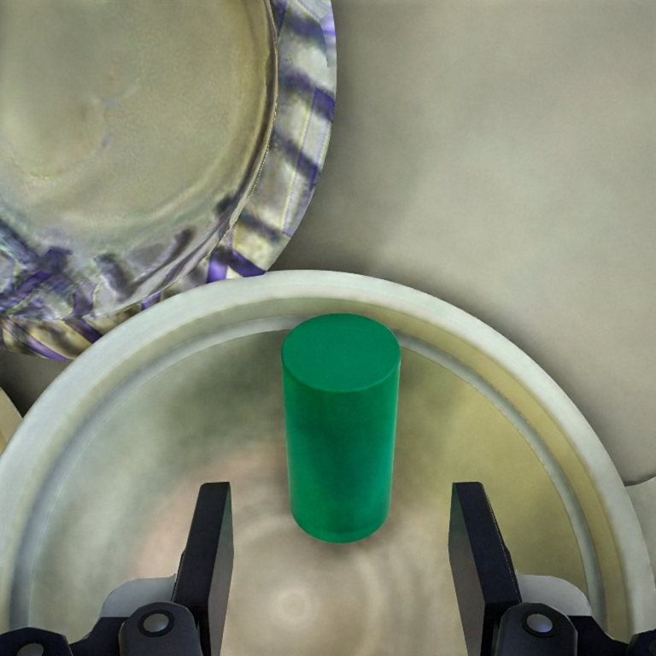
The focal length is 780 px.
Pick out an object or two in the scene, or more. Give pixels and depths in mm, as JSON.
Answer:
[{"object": "green cylinder block", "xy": [330, 465], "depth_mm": 196}]

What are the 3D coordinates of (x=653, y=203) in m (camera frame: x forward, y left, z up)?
(0.208, -0.087, 0.033)

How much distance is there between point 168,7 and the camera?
0.219 m

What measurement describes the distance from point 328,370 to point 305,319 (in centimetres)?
2.5

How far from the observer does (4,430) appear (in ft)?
0.803

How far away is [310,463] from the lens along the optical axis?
19.8 centimetres

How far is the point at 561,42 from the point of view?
0.667 ft

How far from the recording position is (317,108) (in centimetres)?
18.3

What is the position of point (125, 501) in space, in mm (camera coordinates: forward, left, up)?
(211, 55, -47)

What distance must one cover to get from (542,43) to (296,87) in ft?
0.231

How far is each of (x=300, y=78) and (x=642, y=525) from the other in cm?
15.7

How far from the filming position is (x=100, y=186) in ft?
0.768

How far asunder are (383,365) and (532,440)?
0.163 ft

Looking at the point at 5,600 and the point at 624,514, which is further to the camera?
the point at 624,514

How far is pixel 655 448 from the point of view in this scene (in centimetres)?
22.3

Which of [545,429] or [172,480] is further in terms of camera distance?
[172,480]

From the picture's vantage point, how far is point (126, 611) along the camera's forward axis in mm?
134
